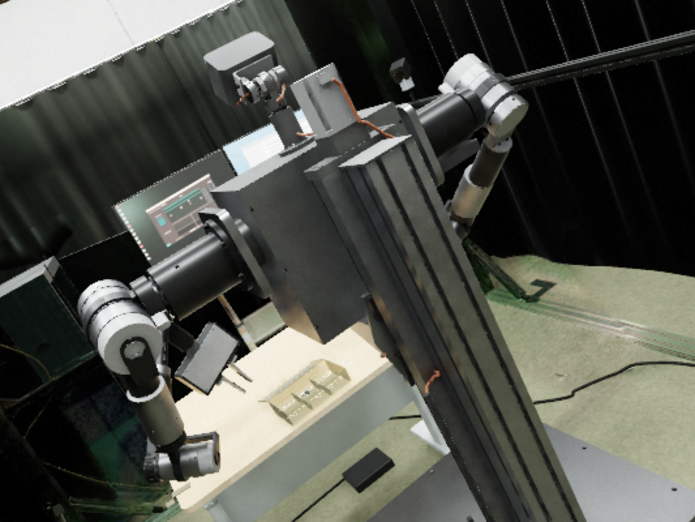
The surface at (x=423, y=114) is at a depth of 3.7 feet.
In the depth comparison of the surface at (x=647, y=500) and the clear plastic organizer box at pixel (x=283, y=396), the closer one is the surface at (x=647, y=500).
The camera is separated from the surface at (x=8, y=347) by 7.7 feet.
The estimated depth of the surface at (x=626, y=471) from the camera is 4.0 feet.
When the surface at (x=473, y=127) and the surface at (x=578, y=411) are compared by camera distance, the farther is the surface at (x=578, y=411).
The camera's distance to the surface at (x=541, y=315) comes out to 8.6 feet.
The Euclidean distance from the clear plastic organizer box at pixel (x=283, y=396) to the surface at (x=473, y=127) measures 2.7 feet.
